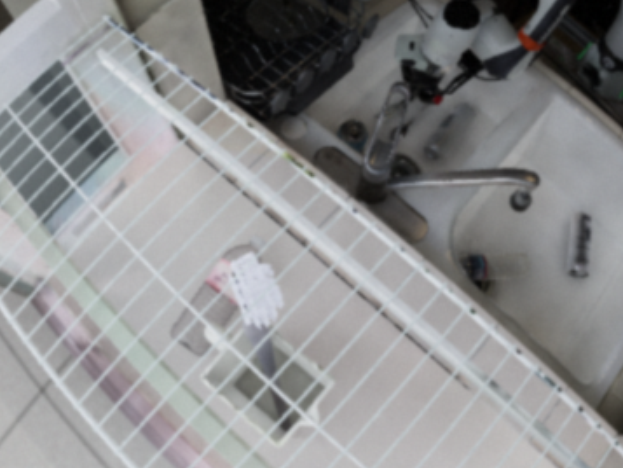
- How far does the point at (374, 259) sit from the can @ (583, 224)?
- 0.642 metres
- Estimate how far from the lens the point at (620, 65) is.
- 1.024 metres
- Please report the distance between the lens and the point at (374, 259).
- 0.738 metres
- Which of the point at (229, 102) and the can @ (583, 224) is the camera farther from?
- The can @ (583, 224)
- Work out how far the point at (428, 124) is from the camera's viewpoint.
- 1.155 metres
- Could you check if the point at (609, 392) is closer to the camera than 2 metres?
- Yep
- Give me the depth of the point at (571, 294).
- 1.056 metres
